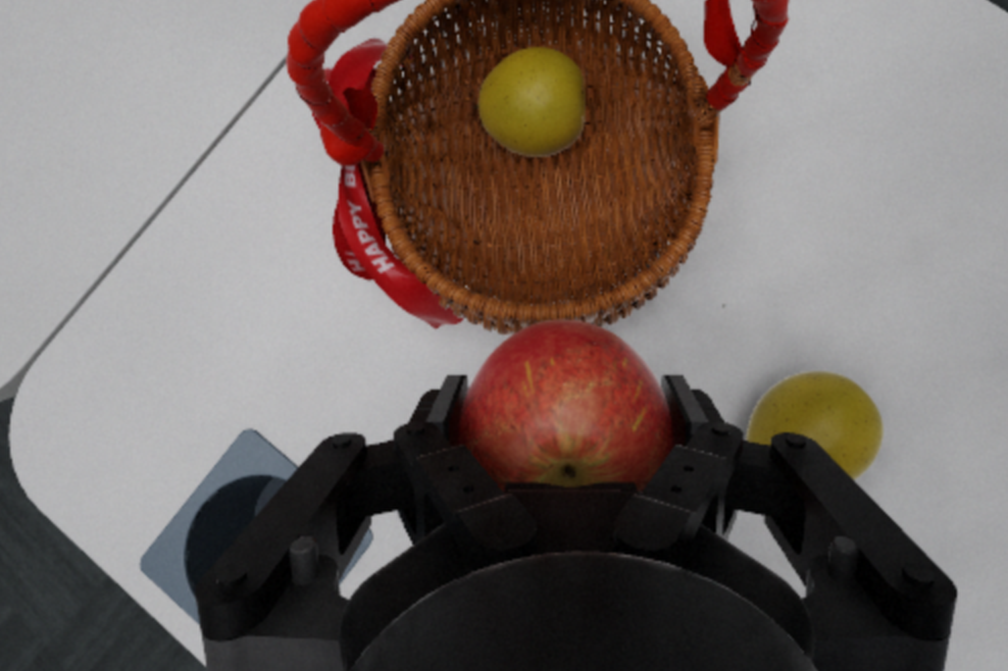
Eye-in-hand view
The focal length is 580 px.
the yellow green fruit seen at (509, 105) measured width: 0.058 m
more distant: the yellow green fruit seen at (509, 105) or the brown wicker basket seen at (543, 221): the brown wicker basket
